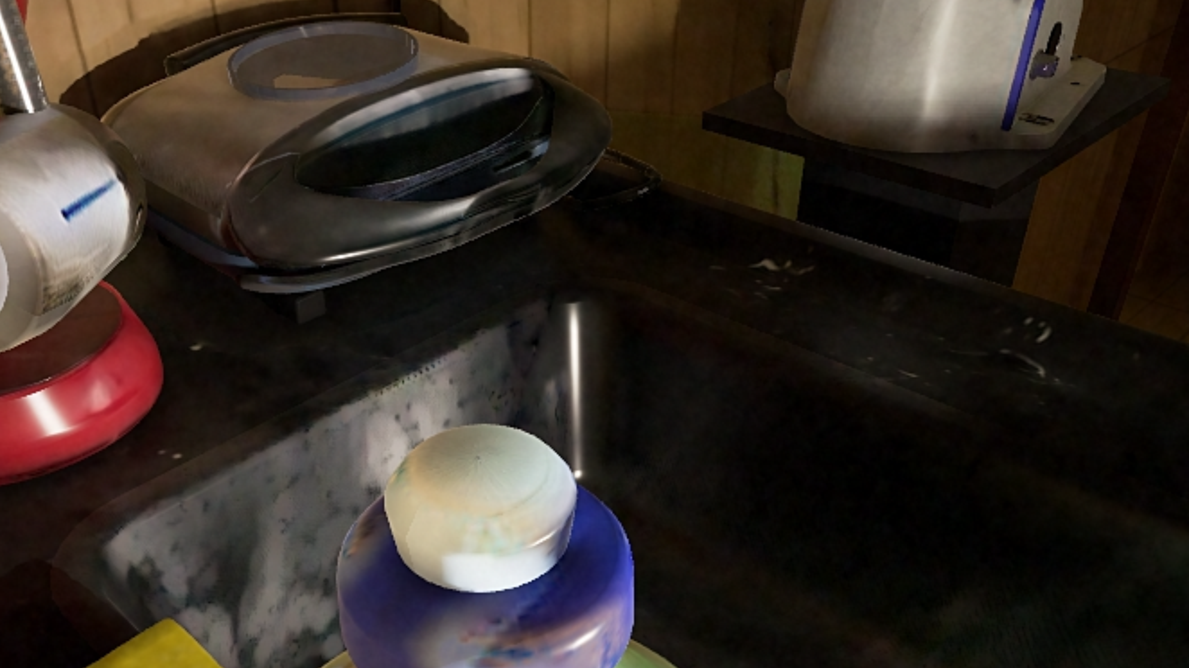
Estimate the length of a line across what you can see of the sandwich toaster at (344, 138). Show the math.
Actual span ≈ 22.0 cm
Opposite edges: (150, 228), (526, 56)
Span in the image = √((526 - 150)² + (228 - 56)²) = 413 px
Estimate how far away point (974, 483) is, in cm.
45.6
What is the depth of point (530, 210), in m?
0.55
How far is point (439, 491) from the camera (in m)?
0.10
